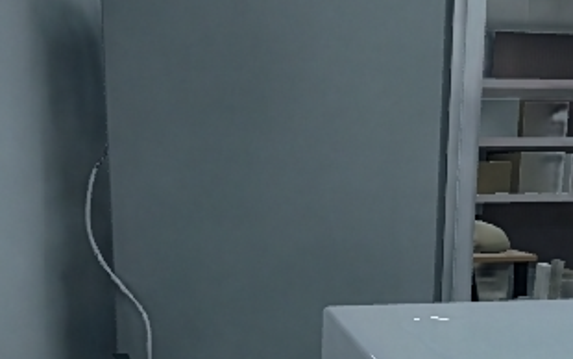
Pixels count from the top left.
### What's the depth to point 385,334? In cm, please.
Roughly 28.1 cm

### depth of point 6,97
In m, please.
Roughly 0.532 m

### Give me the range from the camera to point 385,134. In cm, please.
Roughly 66.3 cm

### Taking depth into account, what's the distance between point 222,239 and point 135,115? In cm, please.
Roughly 19.7 cm

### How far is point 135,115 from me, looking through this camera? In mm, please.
Roughly 552 mm

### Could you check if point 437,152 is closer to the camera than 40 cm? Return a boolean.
False

